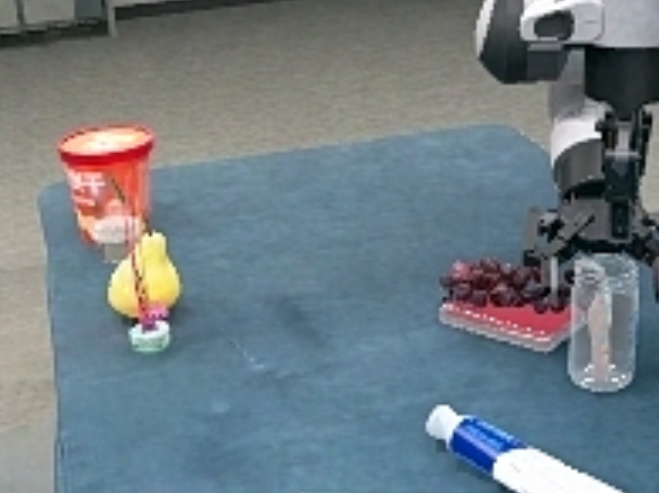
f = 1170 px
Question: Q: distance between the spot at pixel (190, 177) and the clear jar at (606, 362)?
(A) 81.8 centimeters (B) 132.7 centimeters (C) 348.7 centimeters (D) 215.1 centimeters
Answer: (A) 81.8 centimeters

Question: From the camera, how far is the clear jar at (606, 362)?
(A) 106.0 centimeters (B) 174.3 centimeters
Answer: (A) 106.0 centimeters

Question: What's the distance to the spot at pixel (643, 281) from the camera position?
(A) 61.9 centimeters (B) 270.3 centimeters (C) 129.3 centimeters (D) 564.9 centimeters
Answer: (C) 129.3 centimeters

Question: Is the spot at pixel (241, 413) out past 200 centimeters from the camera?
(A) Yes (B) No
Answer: (B) No

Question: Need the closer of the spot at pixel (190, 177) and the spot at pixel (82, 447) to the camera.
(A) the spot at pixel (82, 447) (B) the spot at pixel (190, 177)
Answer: (A) the spot at pixel (82, 447)

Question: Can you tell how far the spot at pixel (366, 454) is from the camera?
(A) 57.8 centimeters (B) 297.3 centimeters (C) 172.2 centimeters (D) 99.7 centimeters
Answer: (D) 99.7 centimeters

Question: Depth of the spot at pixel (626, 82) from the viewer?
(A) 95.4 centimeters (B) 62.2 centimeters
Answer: (A) 95.4 centimeters

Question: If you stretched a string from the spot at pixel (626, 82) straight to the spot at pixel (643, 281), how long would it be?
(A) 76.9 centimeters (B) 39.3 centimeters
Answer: (B) 39.3 centimeters

